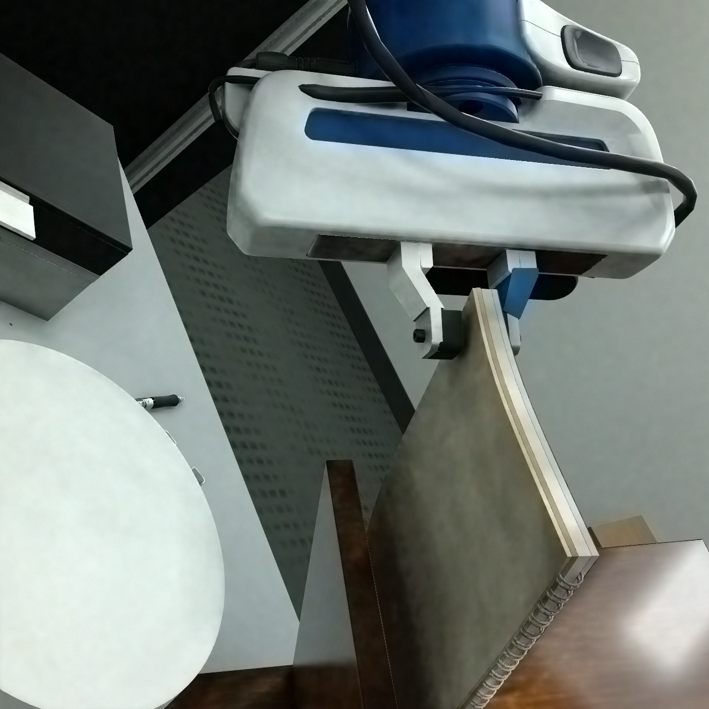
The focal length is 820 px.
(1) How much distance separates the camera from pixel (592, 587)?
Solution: Around 51.9 cm.
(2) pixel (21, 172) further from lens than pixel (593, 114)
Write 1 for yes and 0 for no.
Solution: 1
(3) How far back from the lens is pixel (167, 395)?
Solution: Estimated at 85.2 cm.
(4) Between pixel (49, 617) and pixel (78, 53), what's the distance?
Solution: Around 92.3 cm.
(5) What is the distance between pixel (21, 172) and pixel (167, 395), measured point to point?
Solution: It comes to 28.2 cm.
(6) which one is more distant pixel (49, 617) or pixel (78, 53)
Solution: It's pixel (78, 53).
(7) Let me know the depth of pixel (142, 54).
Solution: The camera is 104.0 cm from pixel (142, 54).
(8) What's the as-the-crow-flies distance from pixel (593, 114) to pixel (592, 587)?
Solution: approx 29.7 cm
